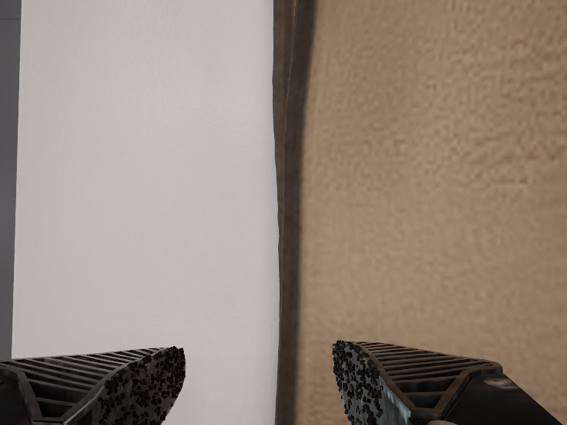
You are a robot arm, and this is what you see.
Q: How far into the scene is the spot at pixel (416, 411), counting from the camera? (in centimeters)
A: 8.7 centimeters
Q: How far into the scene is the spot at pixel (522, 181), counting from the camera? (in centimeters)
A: 18.3 centimeters
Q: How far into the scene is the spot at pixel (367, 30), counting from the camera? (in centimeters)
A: 20.3 centimeters
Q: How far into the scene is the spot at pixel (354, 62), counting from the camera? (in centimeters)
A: 20.6 centimeters
